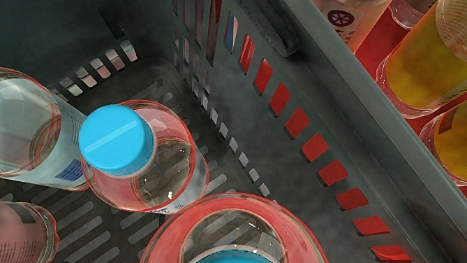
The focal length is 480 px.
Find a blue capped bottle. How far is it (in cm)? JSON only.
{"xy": [33, 115], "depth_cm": 25.1}
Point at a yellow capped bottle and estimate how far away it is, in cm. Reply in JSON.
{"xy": [413, 75], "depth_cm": 33.7}
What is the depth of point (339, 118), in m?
0.199
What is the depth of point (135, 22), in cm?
37.4
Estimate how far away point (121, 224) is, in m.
0.402
